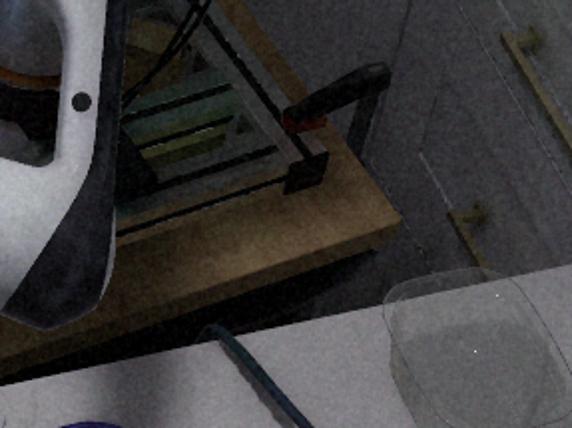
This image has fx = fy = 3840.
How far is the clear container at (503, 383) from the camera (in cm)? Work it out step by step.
True size ≈ 12.0 cm
Edges: (402, 399), (547, 327)
Apparent size = √((547 − 402)² + (399 − 327)²) = 162 px
Distance = focal length × true size ÷ apparent size = 3840 × 12.0 ÷ 162 = 284.4 cm
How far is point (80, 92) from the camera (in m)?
2.452
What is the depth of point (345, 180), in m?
3.254
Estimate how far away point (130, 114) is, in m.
3.208
